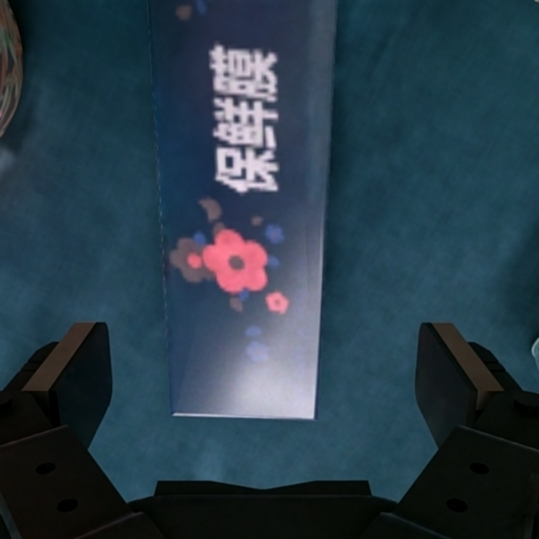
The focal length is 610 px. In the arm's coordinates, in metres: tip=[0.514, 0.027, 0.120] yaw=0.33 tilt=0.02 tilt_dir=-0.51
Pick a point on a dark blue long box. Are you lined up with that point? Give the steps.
Dark blue long box: at (221, 216)
Going straight down, the gripper lands at: (262, 288)
Gap right in the image ≈ -0.013 m
Gap up in the image ≈ 0.024 m
Image right, in the arm's axes = (cos(yaw), sin(yaw)) = (cos(0.33), sin(0.33)) = (0.946, 0.324)
Image up, in the arm's axes = (-sin(yaw), cos(yaw)) = (-0.324, 0.946)
Move = gap right * image right + gap up * image up = -0.013 * (0.946, 0.324) + 0.024 * (-0.324, 0.946) = (-0.020, 0.018) m
Goal = tip + move = (0.514, 0.027) + (-0.020, 0.018) = (0.494, 0.045) m
Distance to move = sqrt((-0.020)^2 + 0.018^2) = 0.027 m
Lined up (within 0.02 m)? 0.027 >= 0.02, so no
